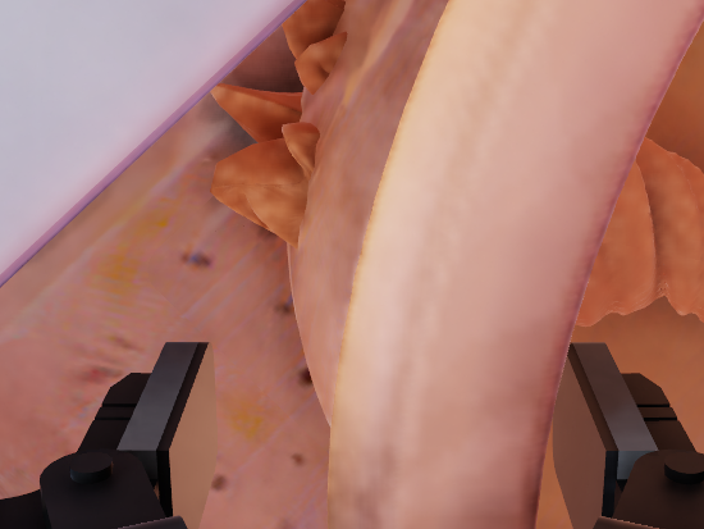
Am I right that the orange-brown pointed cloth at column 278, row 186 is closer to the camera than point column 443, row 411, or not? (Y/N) N
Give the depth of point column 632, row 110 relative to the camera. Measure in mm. about 132 mm
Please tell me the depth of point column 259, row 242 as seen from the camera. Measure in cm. about 29.0 cm
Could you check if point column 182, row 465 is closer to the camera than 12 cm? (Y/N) N
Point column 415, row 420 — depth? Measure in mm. about 136 mm
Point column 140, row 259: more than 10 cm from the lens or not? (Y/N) Y
